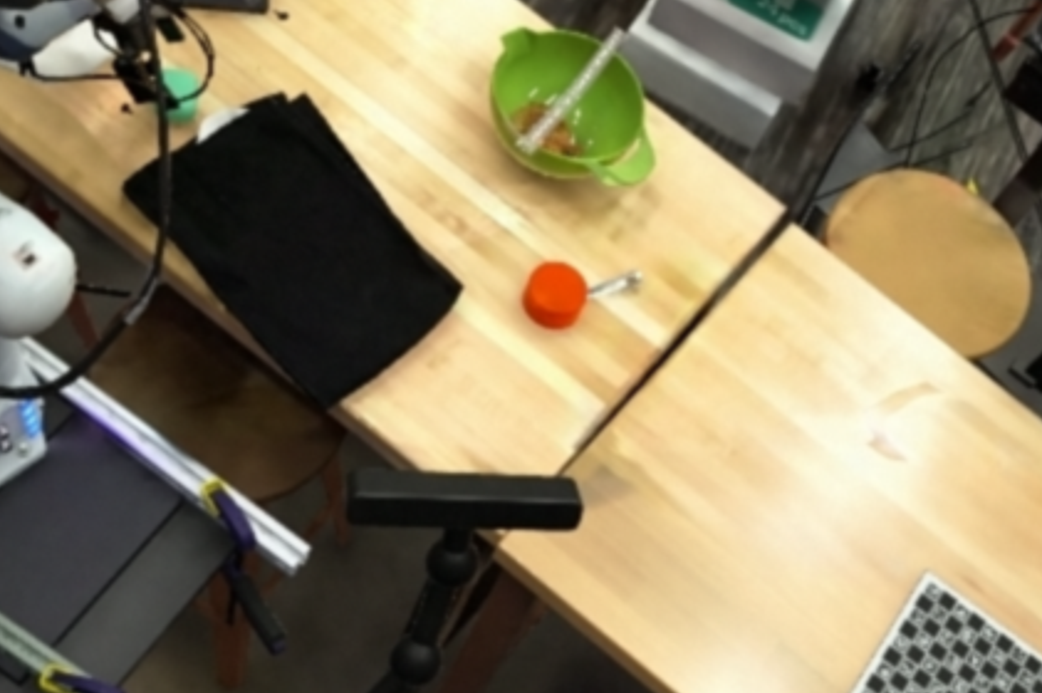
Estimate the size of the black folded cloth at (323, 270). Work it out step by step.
Physical size ~ 36.1 cm
Endpoints: (203, 124), (397, 360)
Apparent size = sqrt((397 - 203)**2 + (360 - 124)**2) = 306 px
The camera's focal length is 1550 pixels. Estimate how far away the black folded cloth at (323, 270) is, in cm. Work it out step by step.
Distance from the camera = focal length * physical size / apparent size = 1550 * 36.1 / 306 = 182.9 cm
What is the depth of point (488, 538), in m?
1.706
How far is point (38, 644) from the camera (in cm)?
151.7
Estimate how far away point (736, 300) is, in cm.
189.1
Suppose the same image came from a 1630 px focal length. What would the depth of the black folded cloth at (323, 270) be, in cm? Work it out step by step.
Distance from the camera = focal length * physical size / apparent size = 1630 * 36.1 / 306 = 192.3 cm
